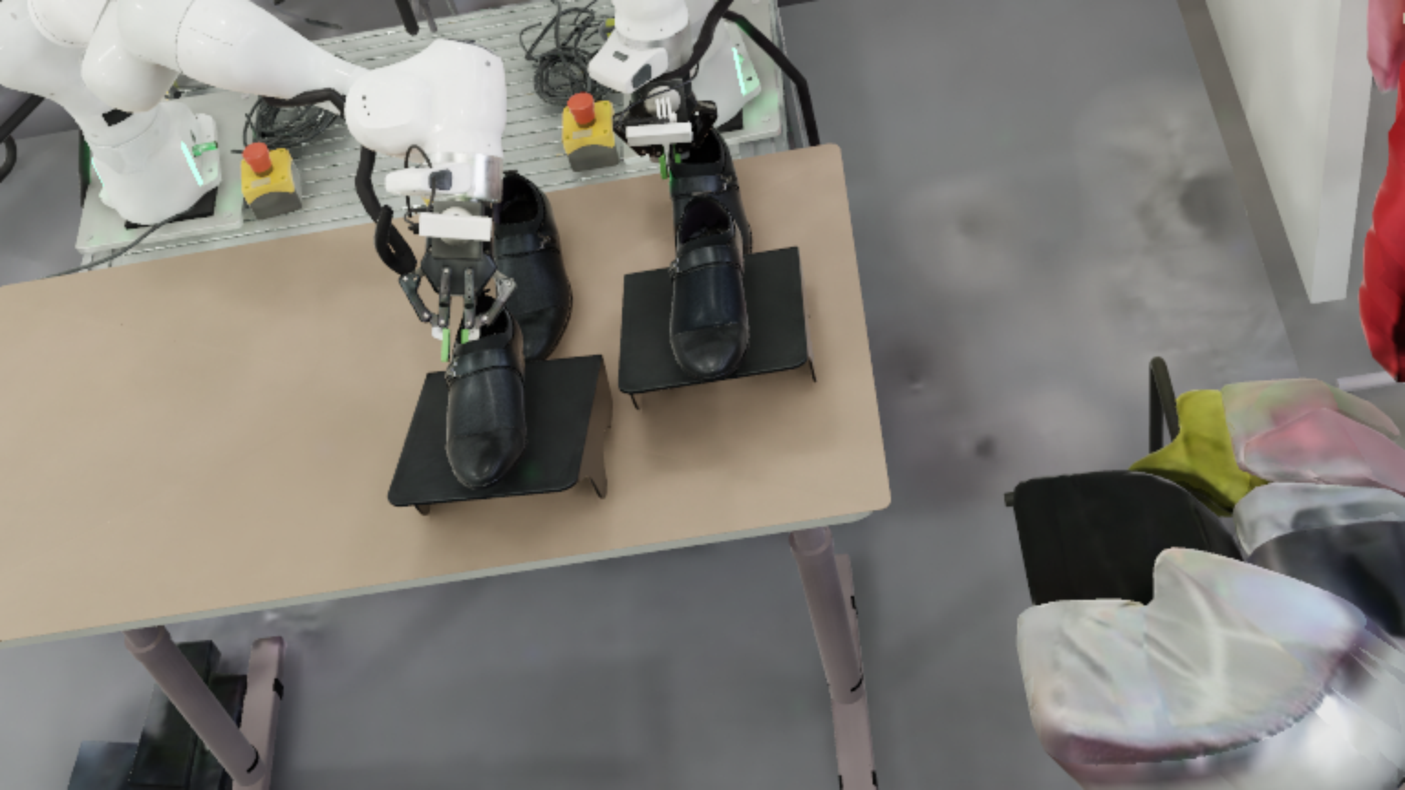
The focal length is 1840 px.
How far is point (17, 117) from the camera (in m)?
3.546
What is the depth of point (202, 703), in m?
2.774
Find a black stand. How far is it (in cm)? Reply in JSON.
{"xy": [783, 337], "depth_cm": 205.2}
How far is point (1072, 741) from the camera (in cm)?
208.4
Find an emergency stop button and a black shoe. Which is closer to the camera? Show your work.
Emergency stop button: at (586, 136), depth ≈ 261.6 cm
Black shoe: at (478, 368), depth ≈ 200.0 cm
Compare the depths: 200.0 < 261.6
Closer to the camera: black shoe
